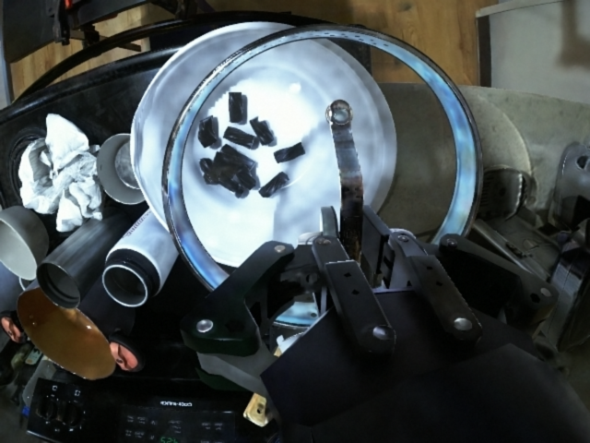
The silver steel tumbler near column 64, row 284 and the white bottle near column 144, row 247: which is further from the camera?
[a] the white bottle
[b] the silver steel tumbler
[b] the silver steel tumbler

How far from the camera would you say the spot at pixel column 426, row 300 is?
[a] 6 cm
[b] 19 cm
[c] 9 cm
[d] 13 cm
[c] 9 cm

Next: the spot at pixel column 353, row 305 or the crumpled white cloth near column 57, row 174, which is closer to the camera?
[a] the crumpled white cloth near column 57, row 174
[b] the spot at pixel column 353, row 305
[b] the spot at pixel column 353, row 305

